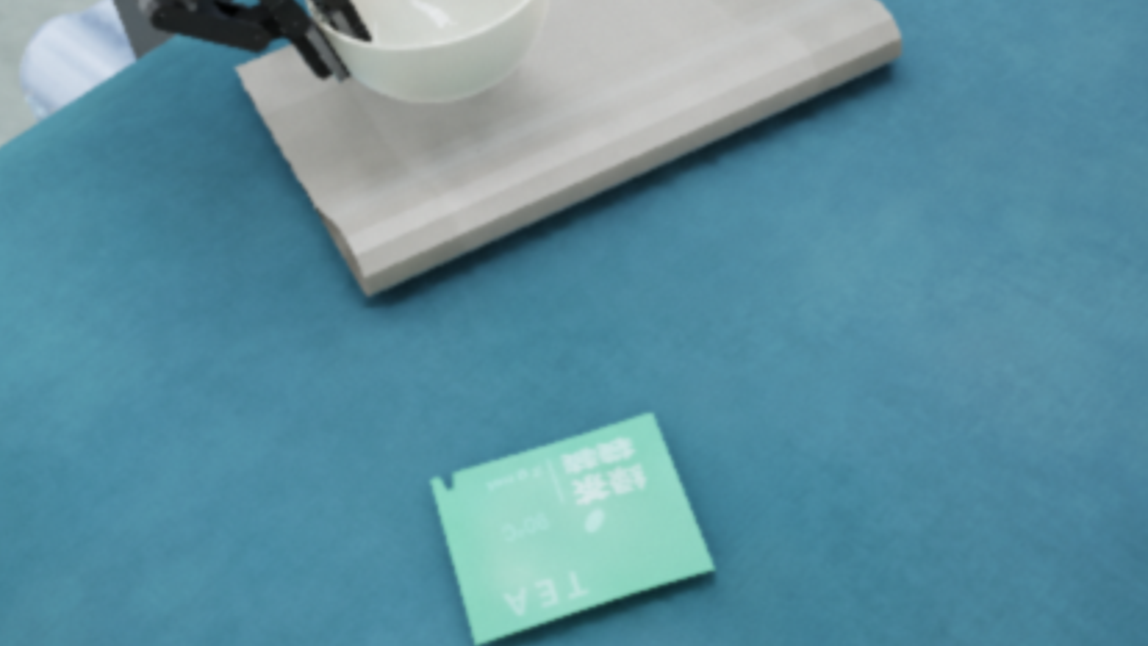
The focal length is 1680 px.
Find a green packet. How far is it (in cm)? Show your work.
Position in the image: (550, 530)
Opposite edges: (453, 562), (681, 490)
Span in the image = √((681 - 453)² + (562 - 490)²) = 239 px
Real span ≈ 9.9 cm
Distance = focal length · real span / span in the image = 1680 · 9.9 / 239 = 69.6 cm
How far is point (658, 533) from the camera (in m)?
0.68
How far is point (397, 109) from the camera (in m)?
0.90
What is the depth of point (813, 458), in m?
0.71
